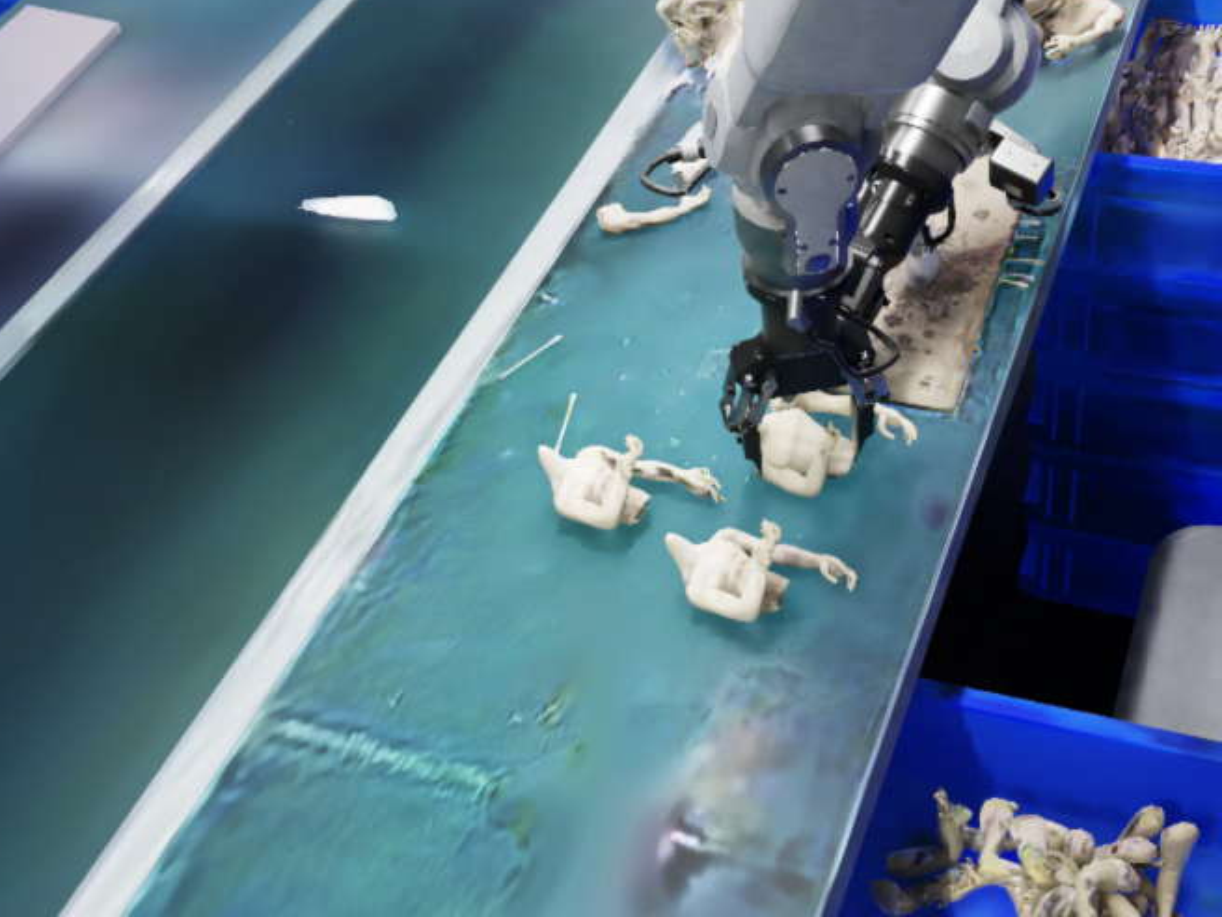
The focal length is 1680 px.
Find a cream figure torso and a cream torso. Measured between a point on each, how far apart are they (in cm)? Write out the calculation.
Cream figure torso: at (712, 574), depth ≈ 110.2 cm
Cream torso: at (796, 433), depth ≈ 118.3 cm
Gap across the image ≈ 11.3 cm
Depth gap = 118.3 - 110.2 = 8.1 cm
Straight-line distance = √(gap across the image² + depth gap²) = √(11.3² + 8.1²) = 13.9 cm
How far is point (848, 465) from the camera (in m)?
1.178
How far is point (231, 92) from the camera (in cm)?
175.2
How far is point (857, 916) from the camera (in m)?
1.121
